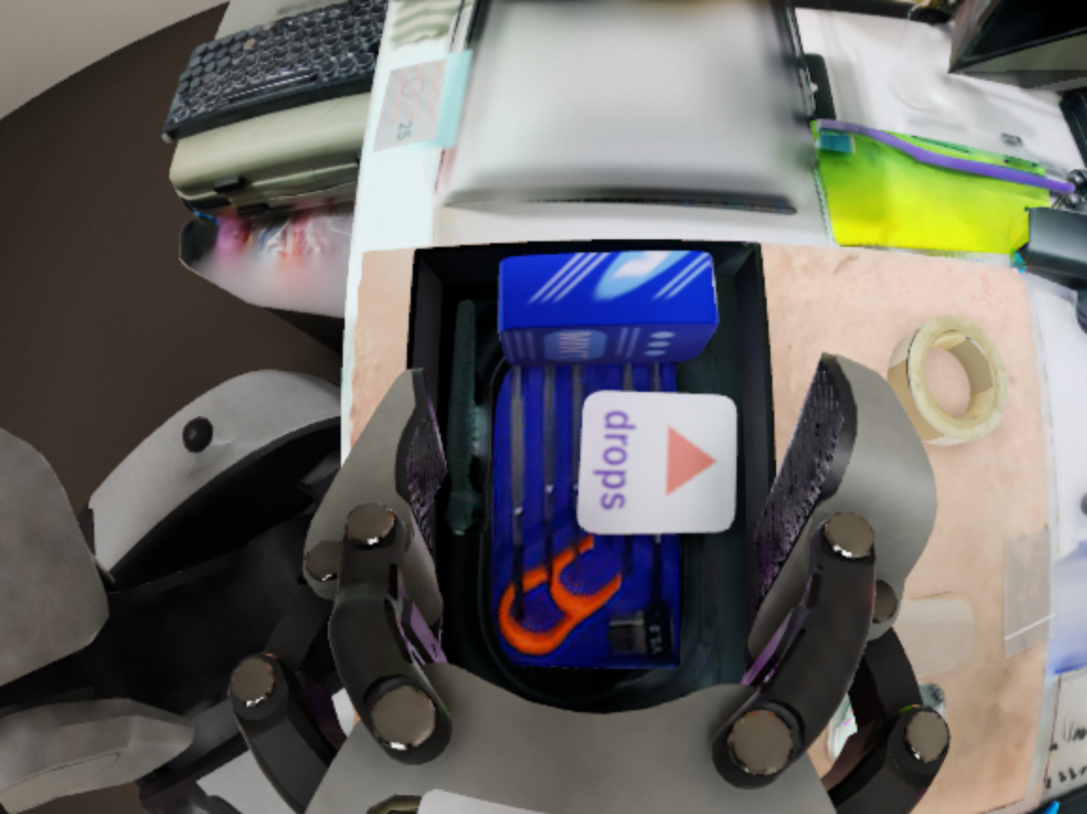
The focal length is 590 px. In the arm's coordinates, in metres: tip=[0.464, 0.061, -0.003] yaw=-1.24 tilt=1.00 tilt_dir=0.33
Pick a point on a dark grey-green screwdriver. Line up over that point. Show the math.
Dark grey-green screwdriver: pixel (473, 453)
Where the gripper would land: (615, 419)
Gap right in the picture ~ -0.047 m
Gap up in the picture ~ -0.013 m
Picture right, in the arm's axes = (cos(yaw), sin(yaw)) = (cos(-1.24), sin(-1.24)) = (0.325, -0.946)
Picture up, in the arm's axes = (-sin(yaw), cos(yaw)) = (0.946, 0.325)
Move = gap right * picture right + gap up * picture up = -0.047 * (0.325, -0.946) + (-0.013) * (0.946, 0.325) = (-0.028, 0.040) m
New position = tip + move = (0.464, 0.061) + (-0.028, 0.040) = (0.436, 0.101) m
Distance to move = sqrt((-0.028)**2 + 0.040**2) = 0.049 m
Lined up already (within 0.02 m)? 0.049 >= 0.02, so no
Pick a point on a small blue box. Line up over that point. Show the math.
Small blue box: pixel (677, 315)
Where the gripper would land: (615, 419)
Gap right in the picture ~ 0.017 m
Gap up in the picture ~ 0.028 m
Picture right, in the arm's axes = (cos(yaw), sin(yaw)) = (cos(-1.24), sin(-1.24)) = (0.325, -0.946)
Picture up, in the arm's axes = (-sin(yaw), cos(yaw)) = (0.946, 0.325)
Move = gap right * picture right + gap up * picture up = 0.017 * (0.325, -0.946) + 0.028 * (0.946, 0.325) = (0.032, -0.007) m
New position = tip + move = (0.464, 0.061) + (0.032, -0.007) = (0.496, 0.054) m
Distance to move = sqrt(0.032**2 + (-0.007)**2) = 0.033 m
Lined up already (within 0.02 m)? 0.033 >= 0.02, so no
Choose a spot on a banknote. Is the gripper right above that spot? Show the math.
Banknote: pixel (415, 121)
Where the gripper would land: (615, 419)
Gap right in the picture ~ -0.115 m
Gap up in the picture ~ 0.167 m
Picture right, in the arm's axes = (cos(yaw), sin(yaw)) = (cos(-1.24), sin(-1.24)) = (0.325, -0.946)
Picture up, in the arm's axes = (-sin(yaw), cos(yaw)) = (0.946, 0.325)
Move = gap right * picture right + gap up * picture up = -0.115 * (0.325, -0.946) + 0.167 * (0.946, 0.325) = (0.121, 0.163) m
New position = tip + move = (0.464, 0.061) + (0.121, 0.163) = (0.585, 0.224) m
Distance to move = sqrt(0.121**2 + 0.163**2) = 0.203 m
Lined up (within 0.02 m)? 0.203 >= 0.02, so no
